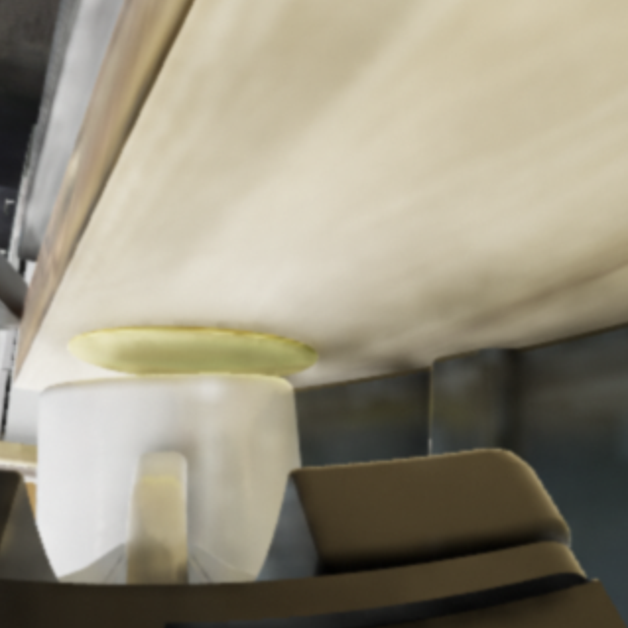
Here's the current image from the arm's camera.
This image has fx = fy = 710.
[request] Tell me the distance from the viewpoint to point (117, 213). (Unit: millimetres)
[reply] about 107 millimetres
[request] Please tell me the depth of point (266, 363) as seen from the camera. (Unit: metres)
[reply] about 0.210 metres
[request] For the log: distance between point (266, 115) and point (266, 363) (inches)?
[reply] about 5.3 inches
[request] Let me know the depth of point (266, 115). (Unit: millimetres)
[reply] about 80 millimetres
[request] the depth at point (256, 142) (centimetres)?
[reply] about 8.7 centimetres
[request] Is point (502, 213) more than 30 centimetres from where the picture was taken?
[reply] no
